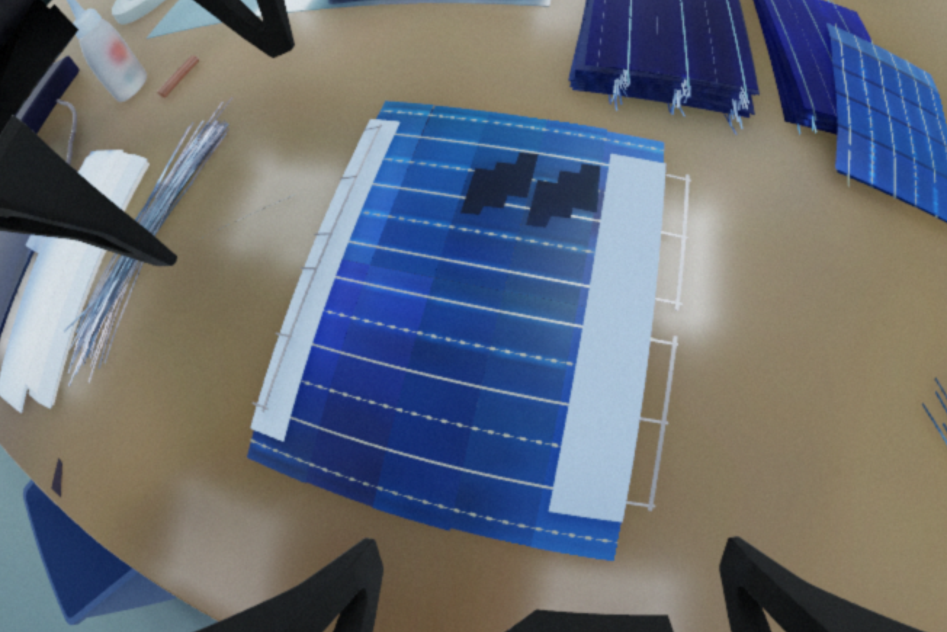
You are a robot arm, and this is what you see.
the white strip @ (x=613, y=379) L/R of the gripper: right
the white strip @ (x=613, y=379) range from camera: 201 millimeters
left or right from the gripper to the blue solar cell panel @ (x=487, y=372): left
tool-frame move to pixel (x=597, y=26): right 32 millimeters, then up 190 millimeters, then forward 219 millimeters
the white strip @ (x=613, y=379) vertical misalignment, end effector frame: up 12 millimeters
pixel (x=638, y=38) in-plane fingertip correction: right 57 millimeters, then up 181 millimeters
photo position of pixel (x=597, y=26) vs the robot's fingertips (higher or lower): higher
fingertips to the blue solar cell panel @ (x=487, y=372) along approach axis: 95 millimeters
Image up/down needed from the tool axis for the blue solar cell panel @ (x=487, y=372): up
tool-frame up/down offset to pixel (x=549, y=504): down 30 millimeters
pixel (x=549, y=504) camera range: 180 millimeters
